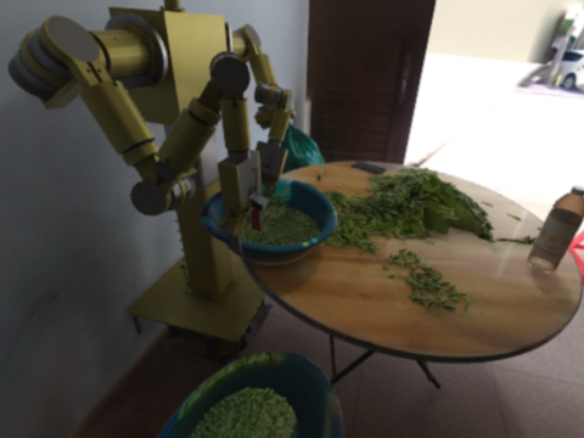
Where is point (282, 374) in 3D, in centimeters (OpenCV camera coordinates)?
(-2.1, 39.1, 83.2)

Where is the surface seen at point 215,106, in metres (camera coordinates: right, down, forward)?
(-0.140, -0.211, 0.632)

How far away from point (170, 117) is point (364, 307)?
0.77 m

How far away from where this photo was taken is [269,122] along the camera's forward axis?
1.31 metres

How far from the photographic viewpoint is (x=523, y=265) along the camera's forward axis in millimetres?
952

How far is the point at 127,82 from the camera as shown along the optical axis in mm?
854

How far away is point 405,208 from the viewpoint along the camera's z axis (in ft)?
3.74

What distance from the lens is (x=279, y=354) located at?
0.83 m

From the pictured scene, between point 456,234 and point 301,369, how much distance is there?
709mm

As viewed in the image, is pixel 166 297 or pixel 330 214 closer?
pixel 330 214

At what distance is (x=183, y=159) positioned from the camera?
2.121 ft

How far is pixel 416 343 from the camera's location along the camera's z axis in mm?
715

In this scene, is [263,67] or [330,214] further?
[263,67]

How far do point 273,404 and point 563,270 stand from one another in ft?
3.08

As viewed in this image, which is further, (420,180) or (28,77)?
(420,180)

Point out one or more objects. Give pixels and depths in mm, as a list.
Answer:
- plastic drink bottle (567, 226): 832 mm

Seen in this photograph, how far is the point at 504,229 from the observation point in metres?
1.14

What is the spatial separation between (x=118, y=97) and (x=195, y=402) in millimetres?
673
